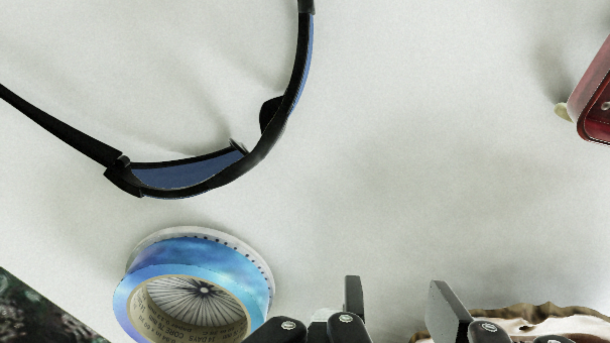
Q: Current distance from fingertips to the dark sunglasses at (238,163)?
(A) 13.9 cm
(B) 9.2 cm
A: B
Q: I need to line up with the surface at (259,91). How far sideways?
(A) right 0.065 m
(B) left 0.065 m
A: B
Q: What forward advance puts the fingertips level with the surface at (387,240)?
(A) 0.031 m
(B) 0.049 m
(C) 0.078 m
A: C
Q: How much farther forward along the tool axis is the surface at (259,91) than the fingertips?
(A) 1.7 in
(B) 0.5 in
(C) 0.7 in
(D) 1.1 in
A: A
